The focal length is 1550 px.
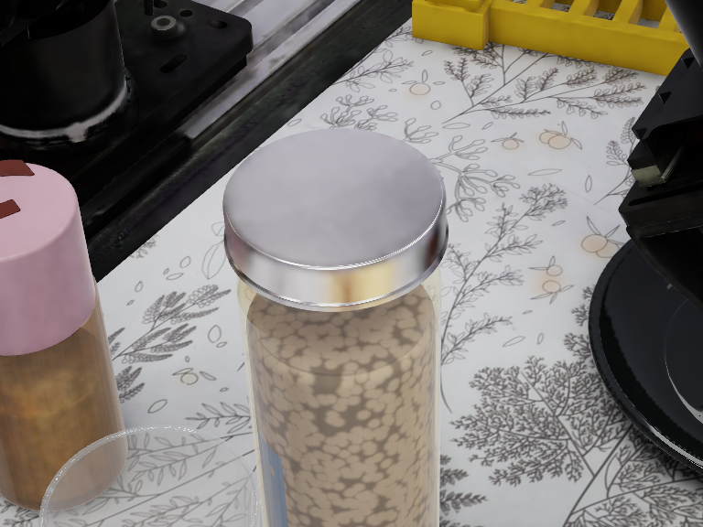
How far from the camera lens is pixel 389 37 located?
28.15 inches

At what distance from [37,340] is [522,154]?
0.844 ft

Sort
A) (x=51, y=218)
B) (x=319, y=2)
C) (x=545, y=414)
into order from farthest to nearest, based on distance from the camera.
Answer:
(x=319, y=2) > (x=545, y=414) > (x=51, y=218)

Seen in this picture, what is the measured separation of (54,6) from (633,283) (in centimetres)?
23.5

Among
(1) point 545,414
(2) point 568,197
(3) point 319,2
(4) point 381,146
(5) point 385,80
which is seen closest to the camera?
(4) point 381,146

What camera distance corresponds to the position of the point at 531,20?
2.268 feet

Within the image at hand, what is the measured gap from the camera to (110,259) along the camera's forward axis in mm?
622

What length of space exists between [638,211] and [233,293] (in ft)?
0.627

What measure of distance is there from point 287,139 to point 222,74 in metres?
0.290

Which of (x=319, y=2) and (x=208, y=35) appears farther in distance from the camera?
(x=319, y=2)

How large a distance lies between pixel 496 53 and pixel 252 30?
0.367ft

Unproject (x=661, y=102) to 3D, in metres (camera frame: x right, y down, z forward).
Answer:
(0.095, -0.049, 0.474)

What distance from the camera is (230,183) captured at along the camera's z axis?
1.320 feet

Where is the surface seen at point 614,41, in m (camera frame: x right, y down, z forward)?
(0.116, -0.097, 0.682)

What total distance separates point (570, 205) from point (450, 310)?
3.07 inches

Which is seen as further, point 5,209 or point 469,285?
point 469,285

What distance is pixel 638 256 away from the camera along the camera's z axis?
1.875 feet

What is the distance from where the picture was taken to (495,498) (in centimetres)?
51.1

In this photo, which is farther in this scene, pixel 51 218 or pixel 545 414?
pixel 545 414

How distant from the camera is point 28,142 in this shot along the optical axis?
0.635m

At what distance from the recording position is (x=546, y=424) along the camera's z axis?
534 millimetres

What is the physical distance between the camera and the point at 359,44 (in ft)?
2.395

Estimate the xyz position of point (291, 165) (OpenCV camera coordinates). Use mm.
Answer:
(-16, -26, 407)
